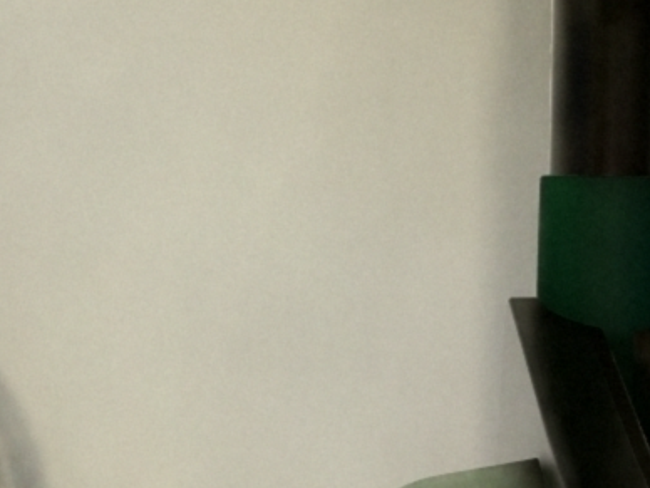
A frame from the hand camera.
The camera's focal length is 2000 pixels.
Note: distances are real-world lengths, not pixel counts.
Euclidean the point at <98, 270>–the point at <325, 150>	34 mm.
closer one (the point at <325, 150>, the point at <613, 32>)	The point at <613, 32>.
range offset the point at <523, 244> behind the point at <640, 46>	102 mm.
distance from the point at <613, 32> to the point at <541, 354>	27 mm.
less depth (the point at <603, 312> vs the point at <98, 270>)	The point at <603, 312>.
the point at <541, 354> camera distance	155 mm.
